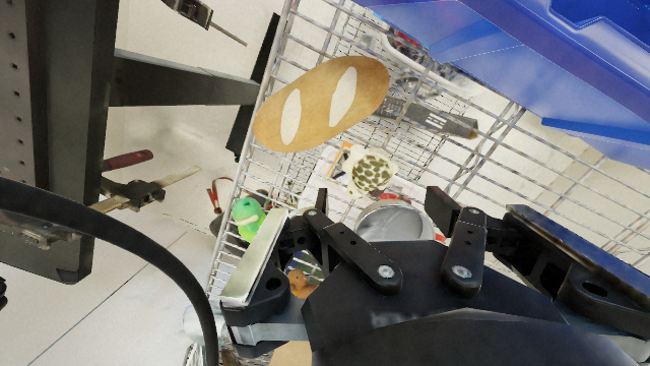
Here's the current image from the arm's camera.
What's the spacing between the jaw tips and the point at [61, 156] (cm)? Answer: 33.9
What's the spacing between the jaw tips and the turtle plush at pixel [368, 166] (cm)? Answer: 4.5
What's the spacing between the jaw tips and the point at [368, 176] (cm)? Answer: 4.4
